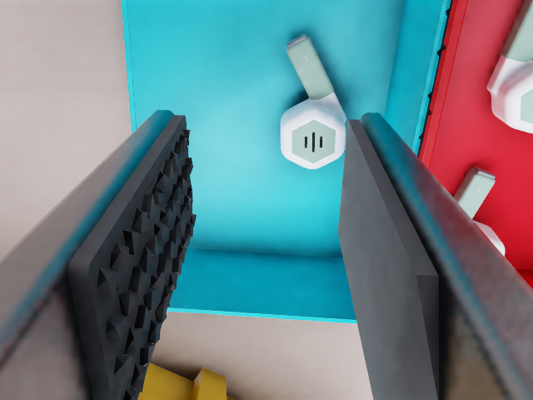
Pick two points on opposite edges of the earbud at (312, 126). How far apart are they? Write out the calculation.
Real size ≈ 2.9 cm
Opposite edges: (311, 169), (315, 51)
Apparent size = sqrt((315 - 311)^2 + (169 - 51)^2) = 118 px
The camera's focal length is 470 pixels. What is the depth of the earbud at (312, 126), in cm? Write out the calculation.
Distance = focal length * real size / apparent size = 470 * 2.9 / 118 = 11.6 cm
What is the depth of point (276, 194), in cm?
14.0
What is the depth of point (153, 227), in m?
0.066
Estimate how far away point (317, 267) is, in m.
0.144
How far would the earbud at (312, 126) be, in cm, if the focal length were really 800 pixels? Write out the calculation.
Distance = focal length * real size / apparent size = 800 * 2.9 / 118 = 19.7 cm
